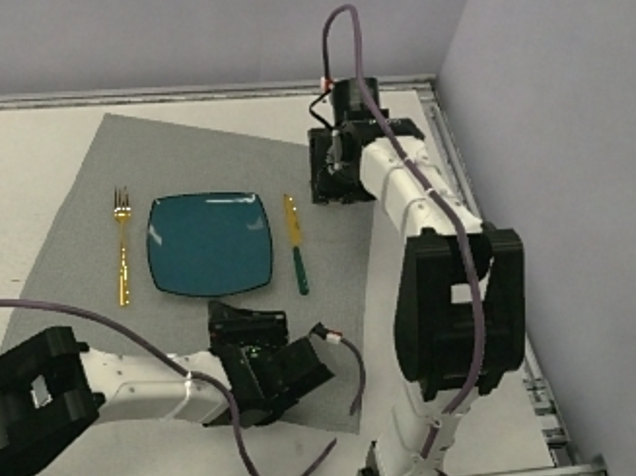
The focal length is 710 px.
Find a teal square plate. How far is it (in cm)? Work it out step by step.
Location: (205, 261)
Endpoints: (146, 244), (271, 244)
Span in the image = 271 - 146 = 125 px
Physical span ~ 19.1 cm
Depth = focal length * physical span / span in the image = 710 * 19.1 / 125 = 108.5 cm
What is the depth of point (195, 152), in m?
1.219
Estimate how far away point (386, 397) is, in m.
0.975
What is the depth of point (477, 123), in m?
1.224
